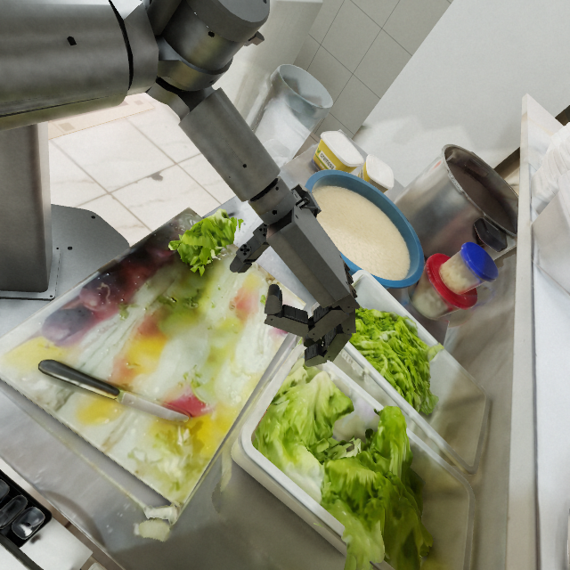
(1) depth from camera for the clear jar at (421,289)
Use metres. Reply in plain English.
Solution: Along the camera's viewing axis, the clear jar at (421,289) is 0.848 meters out.
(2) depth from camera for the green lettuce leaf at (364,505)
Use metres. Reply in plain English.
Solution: Along the camera's viewing axis, the green lettuce leaf at (364,505) is 0.418 meters out.
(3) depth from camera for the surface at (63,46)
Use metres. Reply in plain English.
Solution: Along the camera's viewing axis, the surface at (63,46) is 0.174 meters out.
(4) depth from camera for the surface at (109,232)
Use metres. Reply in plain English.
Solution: Along the camera's viewing axis, the surface at (109,232) is 1.124 meters out.
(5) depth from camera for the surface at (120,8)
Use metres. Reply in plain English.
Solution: Along the camera's viewing axis, the surface at (120,8) is 0.197 meters out.
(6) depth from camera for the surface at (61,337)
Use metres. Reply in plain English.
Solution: Along the camera's viewing axis, the surface at (61,337) is 0.458 meters out.
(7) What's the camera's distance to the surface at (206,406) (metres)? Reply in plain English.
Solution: The surface at (206,406) lies at roughly 0.500 meters from the camera.
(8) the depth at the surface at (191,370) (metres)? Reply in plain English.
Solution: Seen from the camera, the surface at (191,370) lies at a depth of 0.517 meters.
